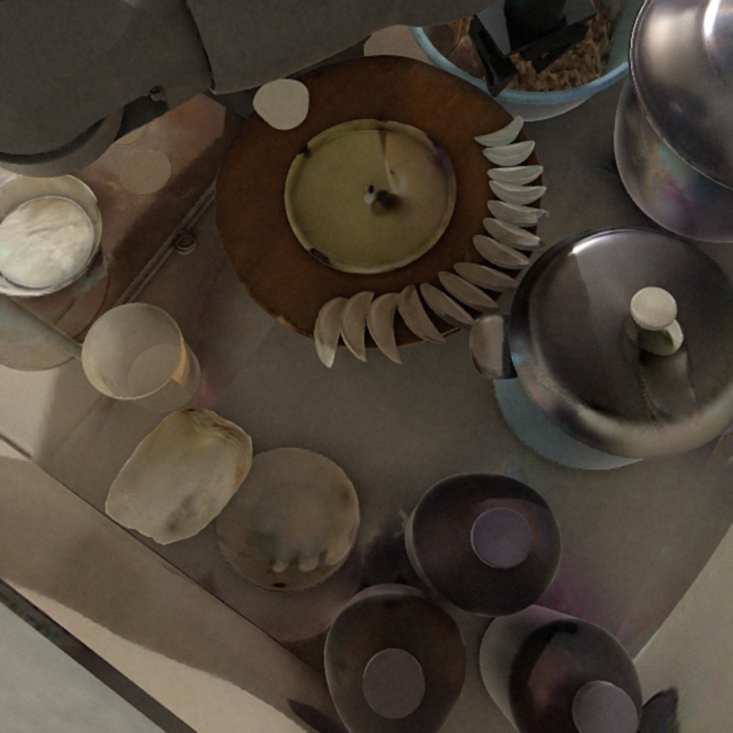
> Any idea how far the beige dish at pixel column 284, row 489 is from the yellowish lid at pixel column 364, row 175? (Unit: cm) Roughly is fine. Return JSON.
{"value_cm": 40}
> Tell me the distance from the viewpoint to the raw dumpling at pixel column 501, row 138. (Unit: cm) Roughly is fine. Return JSON.
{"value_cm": 81}
> Where along the depth axis is the beige dish at pixel column 284, row 489, counting from the camera? (Unit: cm) Roughly is fine. Return JSON.
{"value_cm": 85}
> Estimate the distance from the camera to the dark bottle at pixel column 401, row 648. (Unit: cm) Roughly is fine. Return JSON.
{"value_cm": 53}
